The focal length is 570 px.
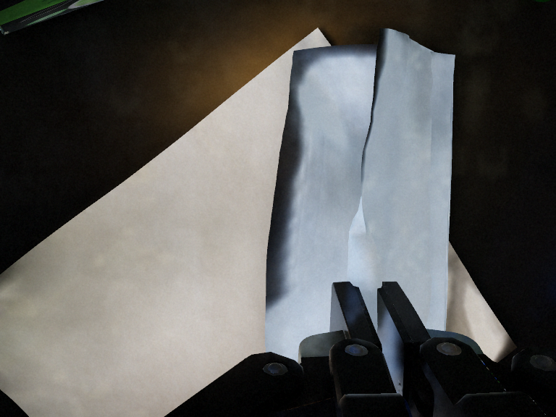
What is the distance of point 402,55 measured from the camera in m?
0.18

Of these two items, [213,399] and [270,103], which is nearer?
[213,399]

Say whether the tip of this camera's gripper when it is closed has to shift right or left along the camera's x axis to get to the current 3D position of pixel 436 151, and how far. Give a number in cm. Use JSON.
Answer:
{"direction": "right", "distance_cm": 3.7}

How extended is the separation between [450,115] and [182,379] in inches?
5.60

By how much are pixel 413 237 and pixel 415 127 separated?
0.138 feet

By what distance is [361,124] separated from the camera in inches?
7.90

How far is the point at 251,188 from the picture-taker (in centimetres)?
20.2

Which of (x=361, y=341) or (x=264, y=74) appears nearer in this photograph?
(x=361, y=341)

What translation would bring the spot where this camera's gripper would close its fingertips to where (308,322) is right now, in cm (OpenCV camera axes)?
(-1.4, 0.9, 3.3)

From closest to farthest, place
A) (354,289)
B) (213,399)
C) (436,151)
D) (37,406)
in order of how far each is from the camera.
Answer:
1. (213,399)
2. (354,289)
3. (37,406)
4. (436,151)

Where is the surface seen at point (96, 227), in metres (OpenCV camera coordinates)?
(-0.058, 0.006, 0.184)

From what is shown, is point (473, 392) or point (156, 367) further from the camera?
point (156, 367)

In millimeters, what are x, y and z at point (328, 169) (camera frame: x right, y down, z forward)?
(17, -13, 191)

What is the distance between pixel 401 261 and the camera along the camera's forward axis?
21.4 centimetres

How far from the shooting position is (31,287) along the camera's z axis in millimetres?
179

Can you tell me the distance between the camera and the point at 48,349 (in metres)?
0.18

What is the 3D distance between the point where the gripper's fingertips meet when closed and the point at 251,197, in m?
0.06

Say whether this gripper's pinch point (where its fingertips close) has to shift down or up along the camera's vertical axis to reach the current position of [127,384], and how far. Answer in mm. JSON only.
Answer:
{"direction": "down", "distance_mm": 29}

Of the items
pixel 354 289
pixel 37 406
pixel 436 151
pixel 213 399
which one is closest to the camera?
pixel 213 399

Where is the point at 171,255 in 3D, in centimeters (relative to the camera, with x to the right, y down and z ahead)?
(-3.6, 1.6, 19.6)

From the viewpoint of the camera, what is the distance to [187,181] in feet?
0.63

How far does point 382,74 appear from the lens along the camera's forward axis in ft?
0.55

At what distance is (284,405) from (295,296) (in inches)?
3.26

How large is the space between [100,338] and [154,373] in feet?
0.08

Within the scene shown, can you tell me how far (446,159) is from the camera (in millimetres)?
224

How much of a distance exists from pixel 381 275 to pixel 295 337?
0.05m

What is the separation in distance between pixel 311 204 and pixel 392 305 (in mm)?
50
